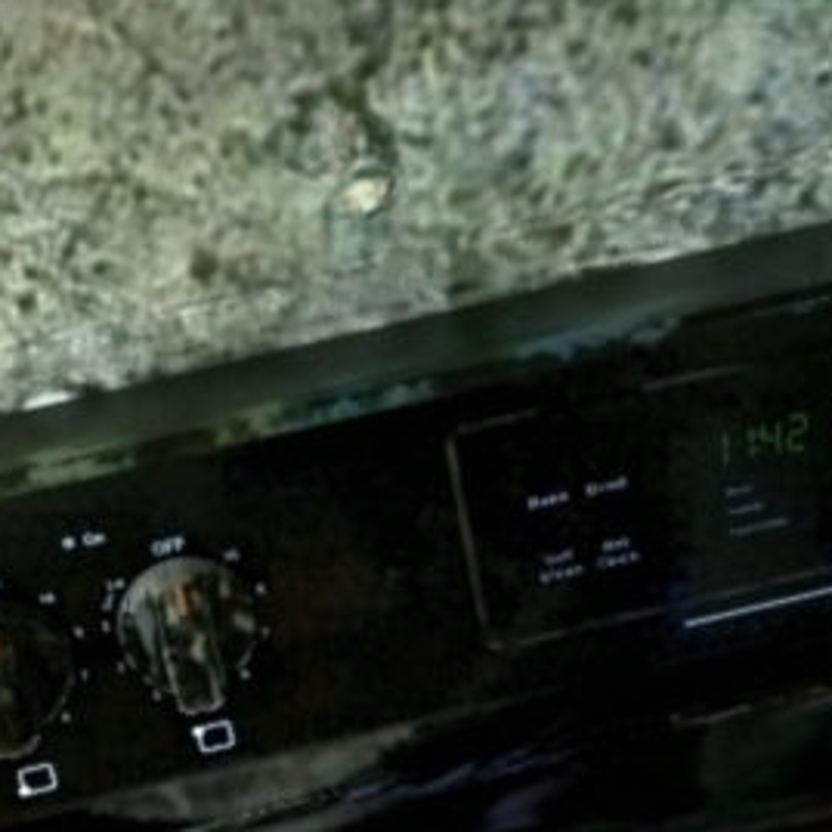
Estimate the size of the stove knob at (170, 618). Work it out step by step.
Actual span ≈ 5.4 cm
Opposite edges: (126, 593), (244, 661)
Span in pixels = √((244 − 126)² + (661 − 593)²) = 136 px
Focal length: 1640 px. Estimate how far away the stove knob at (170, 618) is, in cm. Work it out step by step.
Distance = focal length × actual span ÷ span in pixels = 1640 × 5.4 ÷ 136 = 65.1 cm
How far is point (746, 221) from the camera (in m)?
0.69
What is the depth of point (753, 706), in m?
0.73
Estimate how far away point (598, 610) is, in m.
0.66
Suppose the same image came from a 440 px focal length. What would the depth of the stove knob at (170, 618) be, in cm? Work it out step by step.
Distance = focal length × actual span ÷ span in pixels = 440 × 5.4 ÷ 136 = 17.5 cm
